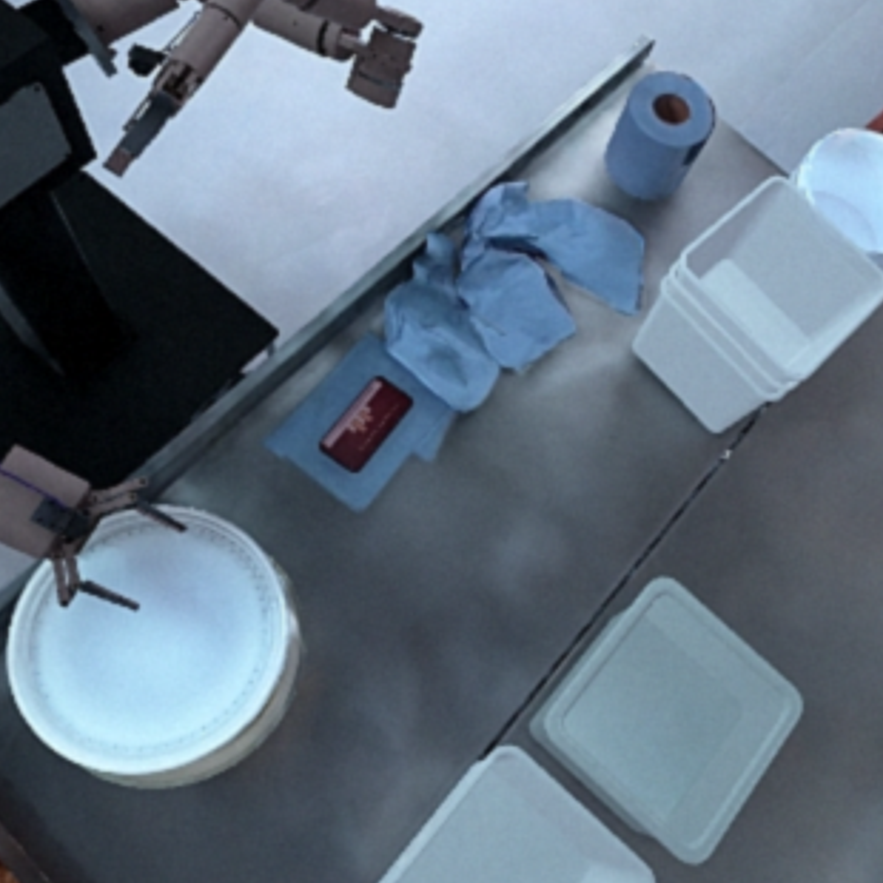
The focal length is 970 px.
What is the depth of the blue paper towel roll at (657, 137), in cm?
161.2
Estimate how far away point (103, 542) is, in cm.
108.7
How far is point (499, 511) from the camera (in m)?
1.445
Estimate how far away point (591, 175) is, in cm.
170.2
